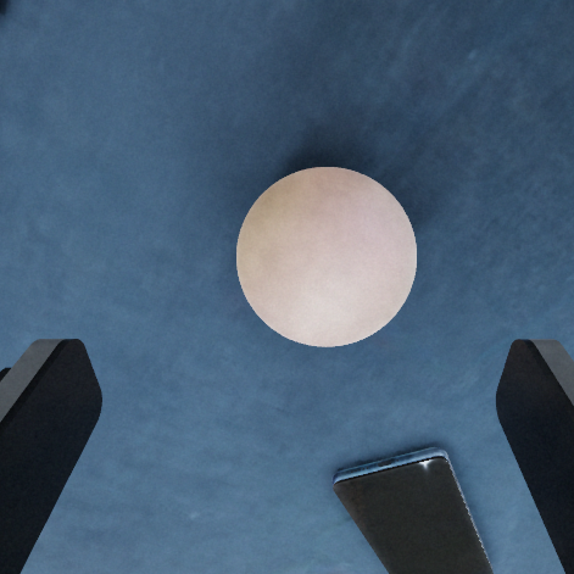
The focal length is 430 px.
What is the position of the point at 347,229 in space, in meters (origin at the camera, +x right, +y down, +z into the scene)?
(0.018, -0.017, 0.122)

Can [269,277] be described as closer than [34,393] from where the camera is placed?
No

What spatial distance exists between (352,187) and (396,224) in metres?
0.018

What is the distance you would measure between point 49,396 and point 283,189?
0.276 ft

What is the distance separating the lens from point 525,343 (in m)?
0.078

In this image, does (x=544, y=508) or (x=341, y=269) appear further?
(x=341, y=269)

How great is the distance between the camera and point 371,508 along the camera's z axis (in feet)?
0.932

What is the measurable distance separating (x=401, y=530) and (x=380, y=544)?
0.070ft

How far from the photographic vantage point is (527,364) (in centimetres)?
7.8

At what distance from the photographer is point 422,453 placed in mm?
258

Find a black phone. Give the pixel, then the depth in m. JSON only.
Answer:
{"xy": [423, 557], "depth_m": 0.318}

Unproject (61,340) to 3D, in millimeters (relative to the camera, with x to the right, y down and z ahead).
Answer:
(-42, 10, 85)

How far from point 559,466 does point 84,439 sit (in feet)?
0.286

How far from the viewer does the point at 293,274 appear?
12.5 cm

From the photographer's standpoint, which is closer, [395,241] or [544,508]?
[544,508]

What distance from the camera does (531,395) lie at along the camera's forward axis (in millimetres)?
76

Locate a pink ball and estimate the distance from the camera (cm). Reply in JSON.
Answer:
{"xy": [328, 283], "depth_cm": 12.3}

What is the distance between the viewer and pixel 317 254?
0.400 ft

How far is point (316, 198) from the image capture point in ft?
0.413
